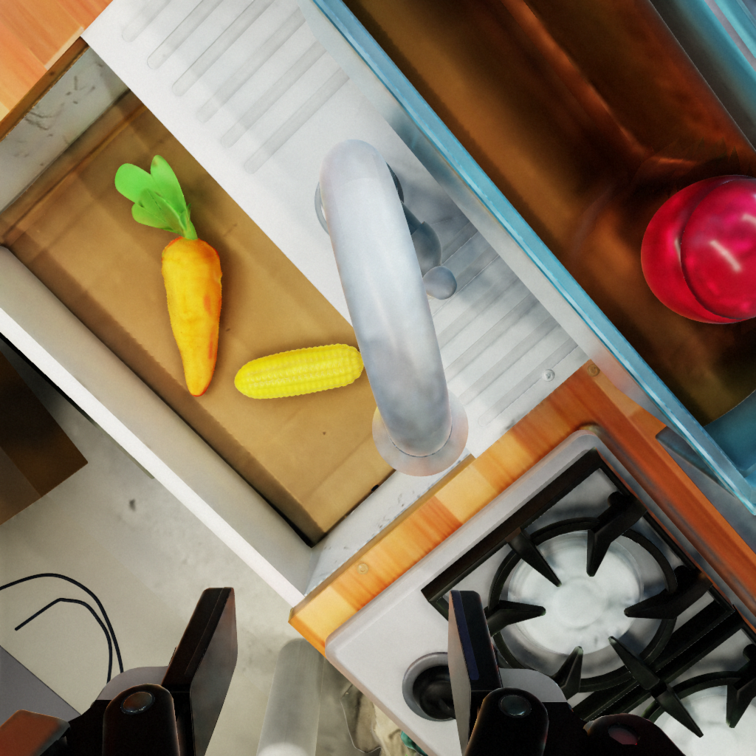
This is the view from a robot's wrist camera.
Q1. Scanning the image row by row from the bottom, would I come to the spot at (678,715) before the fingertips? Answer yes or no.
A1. yes

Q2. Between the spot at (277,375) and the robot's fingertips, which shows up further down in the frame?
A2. the robot's fingertips

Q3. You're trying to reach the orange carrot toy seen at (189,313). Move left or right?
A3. left

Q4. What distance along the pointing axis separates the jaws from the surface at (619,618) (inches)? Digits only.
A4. 7.6

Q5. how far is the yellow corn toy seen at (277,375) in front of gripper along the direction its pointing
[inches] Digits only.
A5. 10.8

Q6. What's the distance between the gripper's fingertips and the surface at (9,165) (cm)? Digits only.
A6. 36.3

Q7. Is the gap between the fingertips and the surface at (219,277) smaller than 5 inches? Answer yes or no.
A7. no

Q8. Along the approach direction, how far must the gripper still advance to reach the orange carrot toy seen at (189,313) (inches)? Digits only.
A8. 10.6

